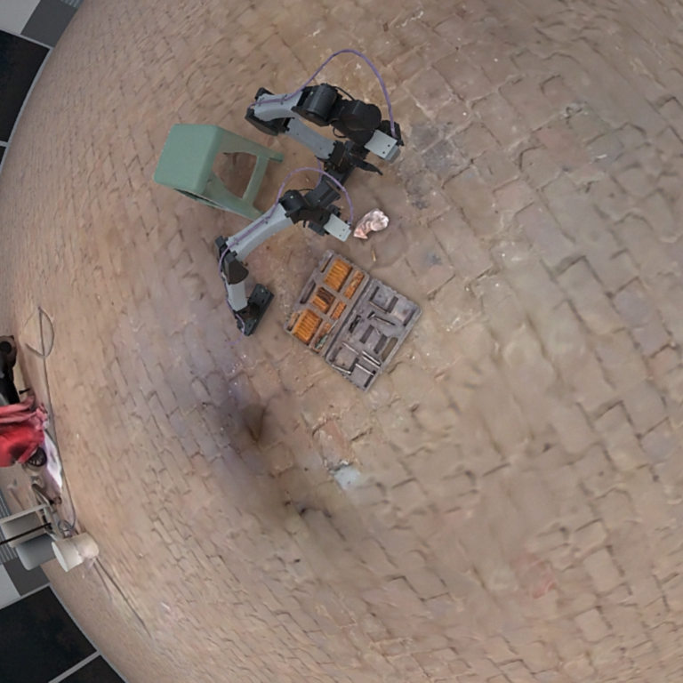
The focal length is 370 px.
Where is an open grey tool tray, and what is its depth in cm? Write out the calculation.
Position in the image: (313, 327)
Endpoints: (323, 357), (375, 279)
Apparent size = sqrt((375 - 323)**2 + (357 - 279)**2) = 94 px
True size ~ 32.3 cm
Distance = focal length * true size / apparent size = 370 * 32.3 / 94 = 127.1 cm
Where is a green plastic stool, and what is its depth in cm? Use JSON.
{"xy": [193, 173], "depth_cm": 98.9}
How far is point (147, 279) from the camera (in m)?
1.58
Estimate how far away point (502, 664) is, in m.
1.13
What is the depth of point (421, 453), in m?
1.19
